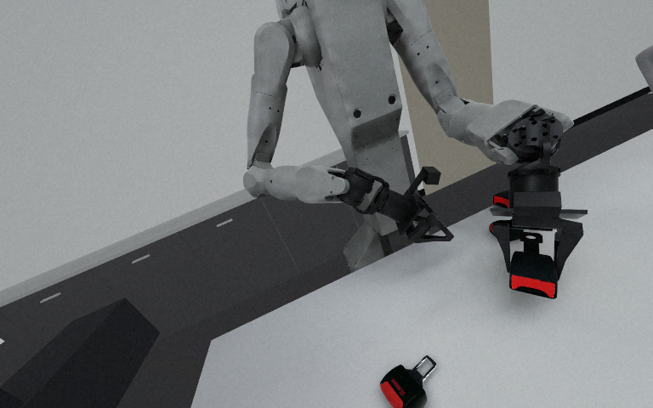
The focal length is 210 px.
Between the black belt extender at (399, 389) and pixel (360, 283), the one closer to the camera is the black belt extender at (399, 389).
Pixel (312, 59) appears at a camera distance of 0.664 m.
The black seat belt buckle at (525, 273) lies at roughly 0.302 m from the camera.
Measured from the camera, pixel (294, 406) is 0.337 m away.
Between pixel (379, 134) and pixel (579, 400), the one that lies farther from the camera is pixel (379, 134).
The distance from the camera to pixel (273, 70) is 0.640 m.
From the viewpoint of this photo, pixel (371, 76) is 0.623 m away.
